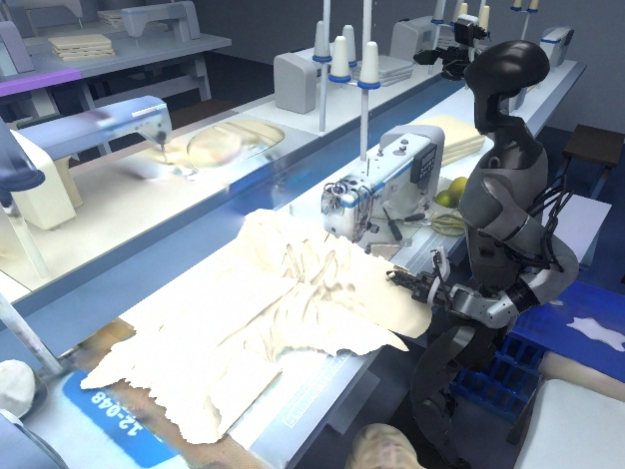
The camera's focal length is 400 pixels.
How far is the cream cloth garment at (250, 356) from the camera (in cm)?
79.8
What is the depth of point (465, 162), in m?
1.581
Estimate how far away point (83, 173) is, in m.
1.378
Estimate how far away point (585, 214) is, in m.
1.926
